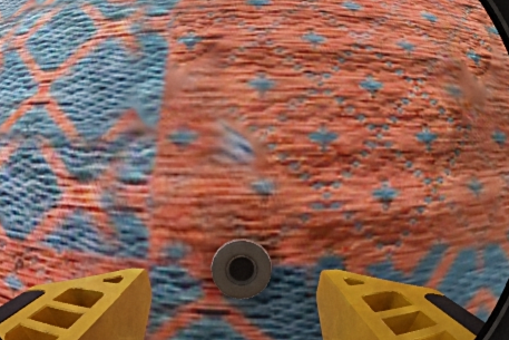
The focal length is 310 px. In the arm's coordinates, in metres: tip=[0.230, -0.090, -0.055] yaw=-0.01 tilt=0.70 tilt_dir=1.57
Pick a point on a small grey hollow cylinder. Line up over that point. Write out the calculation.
Small grey hollow cylinder: at (242, 270)
Going straight down, the gripper lands at: (234, 277)
Gap right in the picture ≈ 0.003 m
Gap up in the picture ≈ 0.003 m
Picture right, in the arm's axes = (cos(yaw), sin(yaw)) = (cos(-0.01), sin(-0.01)) = (1.000, -0.010)
Picture up, in the arm's axes = (-sin(yaw), cos(yaw)) = (0.010, 1.000)
Move = gap right · picture right + gap up · picture up = 0.003 · (1.000, -0.010) + 0.003 · (0.010, 1.000) = (0.003, 0.003) m
Goal = tip + move = (0.230, -0.090) + (0.003, 0.003) = (0.233, -0.087) m
Distance to move = √(0.003² + 0.003²) = 0.004 m
Lined up already (within 0.02 m)? 0.004 < 0.02, so yes
